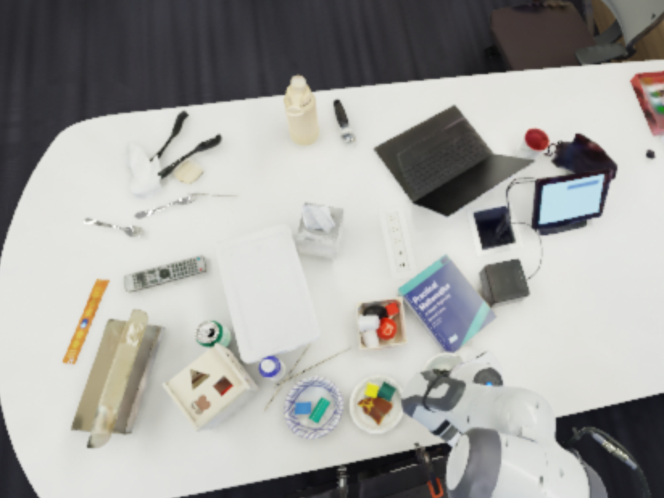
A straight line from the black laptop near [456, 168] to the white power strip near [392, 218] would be 0.9 feet long.
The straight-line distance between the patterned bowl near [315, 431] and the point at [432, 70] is 6.6 feet.
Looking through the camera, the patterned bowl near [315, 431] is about 4.4 feet away.
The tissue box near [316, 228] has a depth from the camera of 4.5 feet.
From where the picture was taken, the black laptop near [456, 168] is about 5.1 feet away.
